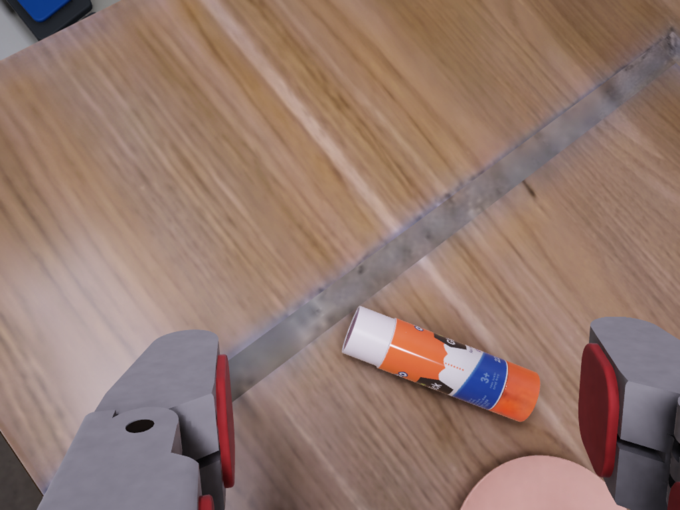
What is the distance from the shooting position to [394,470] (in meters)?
0.308

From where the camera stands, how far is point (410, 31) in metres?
0.388

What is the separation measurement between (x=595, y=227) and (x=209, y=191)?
0.226 metres

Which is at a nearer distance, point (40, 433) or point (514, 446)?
point (40, 433)

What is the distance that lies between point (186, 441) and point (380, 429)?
18.2cm

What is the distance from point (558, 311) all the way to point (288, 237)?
157 millimetres

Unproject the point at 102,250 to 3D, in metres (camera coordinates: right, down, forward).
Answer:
(-0.123, -0.002, 0.318)

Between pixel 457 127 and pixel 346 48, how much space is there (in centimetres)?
8.4

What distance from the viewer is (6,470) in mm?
1052

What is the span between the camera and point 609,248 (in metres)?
0.363

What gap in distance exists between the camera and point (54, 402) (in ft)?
0.963

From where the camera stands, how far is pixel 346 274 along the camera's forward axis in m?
0.334

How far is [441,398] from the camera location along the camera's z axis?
322 mm

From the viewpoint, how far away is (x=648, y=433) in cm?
14.6

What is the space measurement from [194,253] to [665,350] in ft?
0.761

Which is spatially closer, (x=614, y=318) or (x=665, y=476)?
(x=665, y=476)

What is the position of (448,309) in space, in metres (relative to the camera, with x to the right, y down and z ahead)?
(0.059, 0.030, 0.337)

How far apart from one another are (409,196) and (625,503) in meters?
0.224

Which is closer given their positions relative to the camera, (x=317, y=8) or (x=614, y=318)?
(x=614, y=318)

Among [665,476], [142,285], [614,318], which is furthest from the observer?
[142,285]

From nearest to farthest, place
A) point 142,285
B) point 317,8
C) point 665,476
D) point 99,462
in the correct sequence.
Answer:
1. point 99,462
2. point 665,476
3. point 142,285
4. point 317,8

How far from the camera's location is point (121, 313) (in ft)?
1.019

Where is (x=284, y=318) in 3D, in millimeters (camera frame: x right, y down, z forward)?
(-29, 33, 322)
